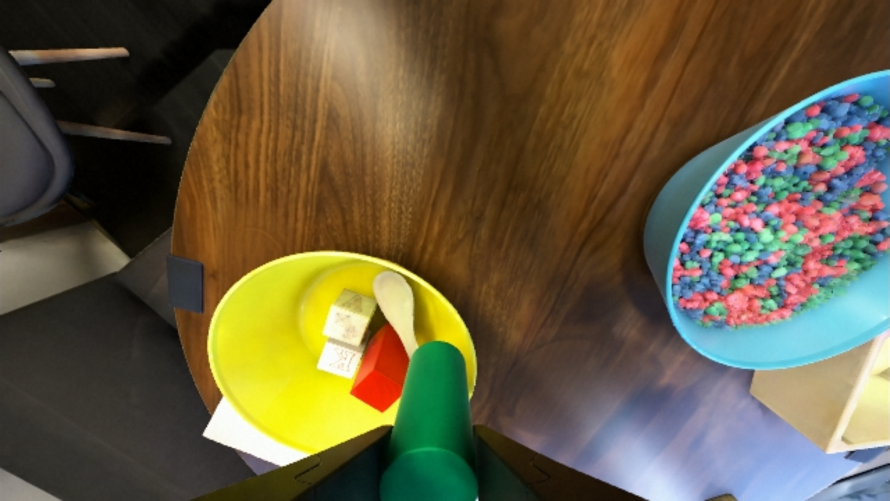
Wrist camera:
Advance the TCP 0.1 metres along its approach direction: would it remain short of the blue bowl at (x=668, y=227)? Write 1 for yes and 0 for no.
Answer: 0
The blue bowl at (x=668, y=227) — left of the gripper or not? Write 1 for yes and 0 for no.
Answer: 0
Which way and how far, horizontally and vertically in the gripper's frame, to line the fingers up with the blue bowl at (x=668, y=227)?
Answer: right: 0.138 metres, up: 0.083 metres
